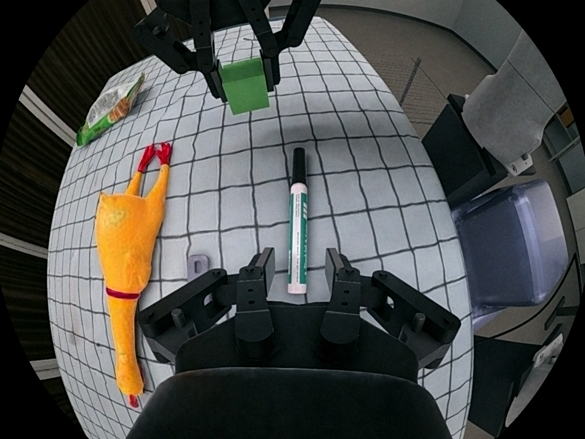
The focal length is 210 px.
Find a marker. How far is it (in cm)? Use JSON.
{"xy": [299, 200], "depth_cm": 19.1}
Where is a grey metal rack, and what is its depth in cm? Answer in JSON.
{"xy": [401, 100], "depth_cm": 74.4}
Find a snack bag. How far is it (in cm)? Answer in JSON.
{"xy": [111, 103], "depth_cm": 25.4}
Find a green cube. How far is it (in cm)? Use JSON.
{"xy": [241, 75], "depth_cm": 13.5}
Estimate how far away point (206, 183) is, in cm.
22.0
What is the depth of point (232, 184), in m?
0.217
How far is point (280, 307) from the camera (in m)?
0.081
